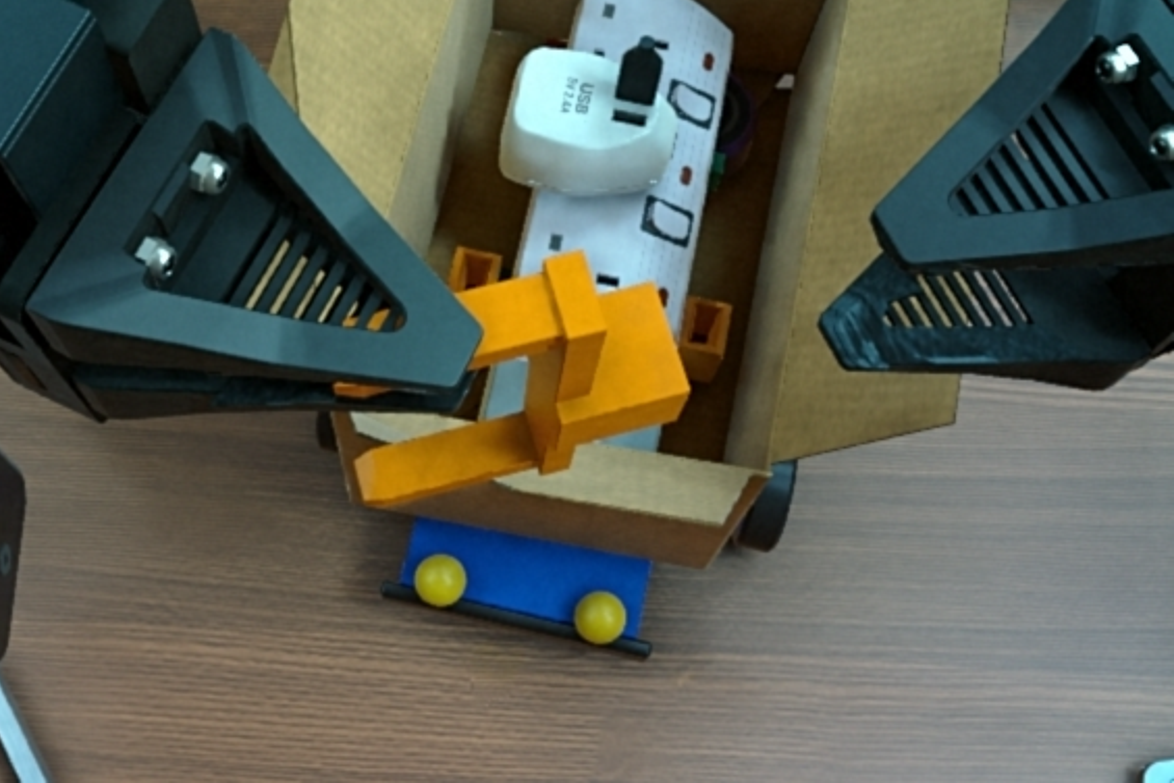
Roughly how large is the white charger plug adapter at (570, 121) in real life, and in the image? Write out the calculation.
Actual size ≈ 6.4 cm
Opposite edges: (503, 130), (672, 109)
Size in pixels = sqrt((672 - 503)^2 + (130 - 109)^2) = 170 px
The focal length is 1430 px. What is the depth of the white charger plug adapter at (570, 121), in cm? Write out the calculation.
Distance from the camera = focal length * actual size / size in pixels = 1430 * 6.4 / 170 = 53.8 cm
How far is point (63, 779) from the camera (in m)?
0.561
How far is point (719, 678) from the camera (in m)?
0.585
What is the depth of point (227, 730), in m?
0.570
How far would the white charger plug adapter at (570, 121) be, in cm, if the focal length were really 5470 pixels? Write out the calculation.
Distance from the camera = focal length * actual size / size in pixels = 5470 * 6.4 / 170 = 205.9 cm
